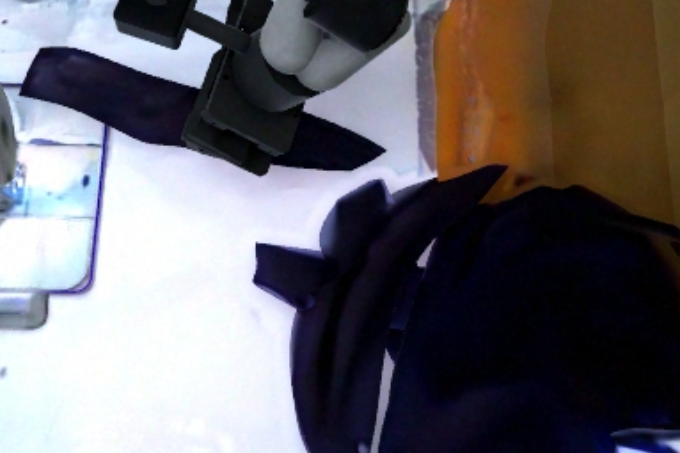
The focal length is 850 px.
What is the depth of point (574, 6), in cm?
78.7
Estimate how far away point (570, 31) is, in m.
0.779
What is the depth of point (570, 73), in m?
0.768
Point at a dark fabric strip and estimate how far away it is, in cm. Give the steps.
Location: (70, 71)
Endpoints: (102, 124), (123, 64)
Span in pixels = sqrt((123 - 102)^2 + (124 - 64)^2) = 64 px
Physical span ≈ 5.7 cm
Distance = focal length * physical span / span in pixels = 850 * 5.7 / 64 = 75.7 cm
